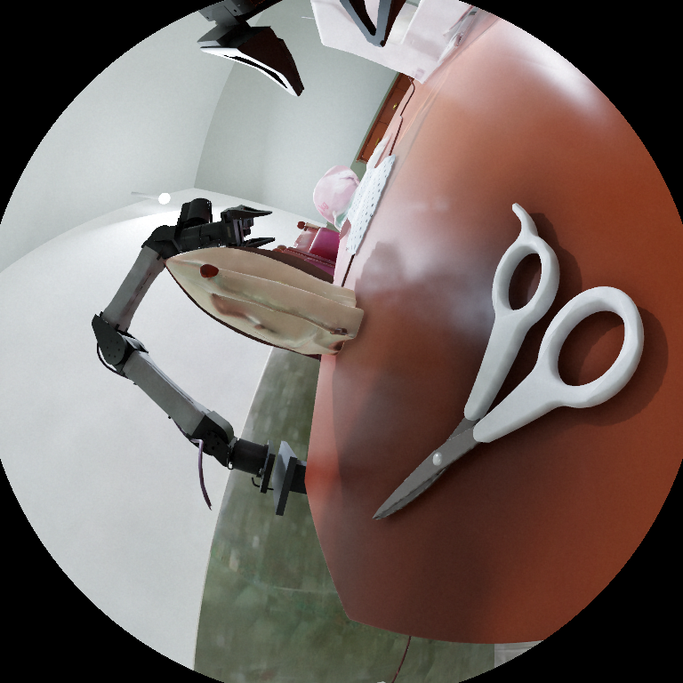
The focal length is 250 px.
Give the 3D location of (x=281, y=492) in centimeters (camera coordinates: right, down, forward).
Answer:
(-9.3, 23.2, 32.8)

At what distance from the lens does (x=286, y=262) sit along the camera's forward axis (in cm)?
29.7

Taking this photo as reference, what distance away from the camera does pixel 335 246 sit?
100.8 cm

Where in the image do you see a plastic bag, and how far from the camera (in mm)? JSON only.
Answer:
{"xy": [333, 196], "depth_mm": 872}

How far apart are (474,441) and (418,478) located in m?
0.030

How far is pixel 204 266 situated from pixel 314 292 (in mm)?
135

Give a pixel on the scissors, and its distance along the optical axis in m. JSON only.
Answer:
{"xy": [510, 323], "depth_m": 0.062}

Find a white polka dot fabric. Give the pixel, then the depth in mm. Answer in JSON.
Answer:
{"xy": [375, 185], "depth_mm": 407}

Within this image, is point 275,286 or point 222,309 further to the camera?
point 222,309

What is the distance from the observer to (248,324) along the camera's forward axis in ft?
0.846

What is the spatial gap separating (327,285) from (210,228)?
0.328 m

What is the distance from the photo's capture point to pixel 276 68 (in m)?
0.076

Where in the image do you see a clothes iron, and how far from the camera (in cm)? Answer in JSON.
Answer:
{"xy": [266, 281], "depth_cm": 20.6}

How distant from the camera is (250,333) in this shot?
10.80 inches

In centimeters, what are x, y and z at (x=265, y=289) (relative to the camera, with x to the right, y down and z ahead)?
(-6.5, -4.4, 20.2)

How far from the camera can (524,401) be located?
0.049m

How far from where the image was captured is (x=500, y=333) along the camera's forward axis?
6.5 centimetres

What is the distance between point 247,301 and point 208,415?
0.296 metres

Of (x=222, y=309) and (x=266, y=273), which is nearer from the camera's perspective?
(x=222, y=309)

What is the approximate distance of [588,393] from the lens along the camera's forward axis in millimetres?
33

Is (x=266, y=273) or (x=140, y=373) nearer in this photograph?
(x=266, y=273)
